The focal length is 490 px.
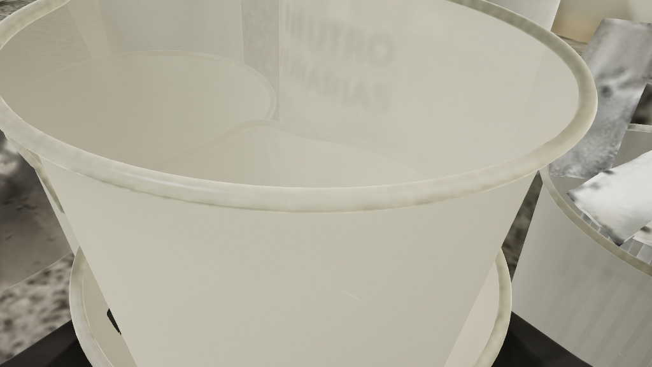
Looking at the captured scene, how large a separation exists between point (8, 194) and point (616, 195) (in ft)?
1.746

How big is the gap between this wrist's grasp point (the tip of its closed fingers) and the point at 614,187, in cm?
9.2

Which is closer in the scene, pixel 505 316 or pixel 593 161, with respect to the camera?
pixel 505 316

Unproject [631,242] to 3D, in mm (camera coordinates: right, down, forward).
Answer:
(81, 16, 131)

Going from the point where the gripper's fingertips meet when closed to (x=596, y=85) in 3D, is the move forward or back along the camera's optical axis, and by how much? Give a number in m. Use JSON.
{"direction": "forward", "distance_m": 0.037}

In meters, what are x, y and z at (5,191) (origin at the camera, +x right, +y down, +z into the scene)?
(-0.322, 0.008, 0.494)

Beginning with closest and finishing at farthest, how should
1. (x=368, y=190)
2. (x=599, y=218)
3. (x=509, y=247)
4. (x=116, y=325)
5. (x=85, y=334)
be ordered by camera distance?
(x=368, y=190) → (x=85, y=334) → (x=116, y=325) → (x=599, y=218) → (x=509, y=247)

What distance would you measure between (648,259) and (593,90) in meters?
0.088

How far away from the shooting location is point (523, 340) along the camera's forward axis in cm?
8.2

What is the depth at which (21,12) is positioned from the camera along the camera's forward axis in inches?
2.71

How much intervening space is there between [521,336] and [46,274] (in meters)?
0.205

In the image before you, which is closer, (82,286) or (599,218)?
(82,286)

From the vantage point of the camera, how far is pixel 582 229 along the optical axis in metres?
0.116

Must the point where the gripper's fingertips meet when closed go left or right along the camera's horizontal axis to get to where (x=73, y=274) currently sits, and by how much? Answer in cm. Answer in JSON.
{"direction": "left", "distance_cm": 3.8}

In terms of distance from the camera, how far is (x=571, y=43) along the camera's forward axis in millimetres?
200

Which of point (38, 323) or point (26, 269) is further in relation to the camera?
point (26, 269)

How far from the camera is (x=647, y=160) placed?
14.6 centimetres

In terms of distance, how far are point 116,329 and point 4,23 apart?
61 millimetres

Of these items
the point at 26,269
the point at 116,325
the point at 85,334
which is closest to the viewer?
the point at 85,334

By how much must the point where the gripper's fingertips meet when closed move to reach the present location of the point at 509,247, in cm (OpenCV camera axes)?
(9.5, 0.3, 12.9)

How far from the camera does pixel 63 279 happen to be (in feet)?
0.702

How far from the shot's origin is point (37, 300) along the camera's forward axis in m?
0.204

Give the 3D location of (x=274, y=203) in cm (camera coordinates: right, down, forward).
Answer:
(-0.4, 0.2, 3.9)

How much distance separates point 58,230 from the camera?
0.451 meters

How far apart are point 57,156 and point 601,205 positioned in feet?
0.424

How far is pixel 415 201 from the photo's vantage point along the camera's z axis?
0.134ft
